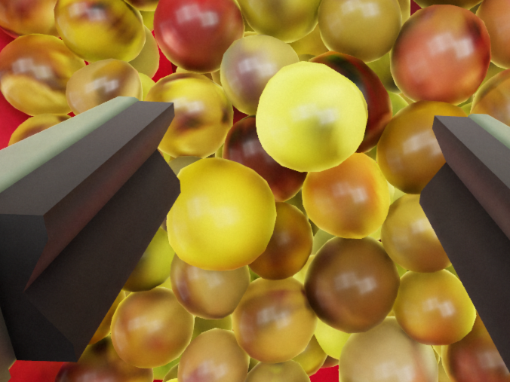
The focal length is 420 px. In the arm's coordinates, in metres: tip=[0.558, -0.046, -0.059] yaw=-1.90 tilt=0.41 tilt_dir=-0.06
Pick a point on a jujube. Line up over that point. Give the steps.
Jujube: pixel (311, 100)
Going straight down, the gripper lands at: (311, 151)
Error right in the picture ≈ 0.000 m
Error up in the picture ≈ 0.014 m
Picture right, in the arm's axes = (cos(yaw), sin(yaw)) = (cos(-1.90), sin(-1.90)) = (-0.323, -0.946)
Picture up, in the arm's axes = (-sin(yaw), cos(yaw)) = (0.946, -0.323)
Move = error right × picture right + error up × picture up = 0.000 × (-0.323, -0.946) + 0.014 × (0.946, -0.323) = (0.013, -0.005) m
New position = tip + move = (0.558, -0.046) + (0.013, -0.005) = (0.571, -0.051) m
Distance to move = √(0.013² + (-0.005)²) = 0.014 m
Already lined up (within 0.02 m)? 0.014 < 0.02, so yes
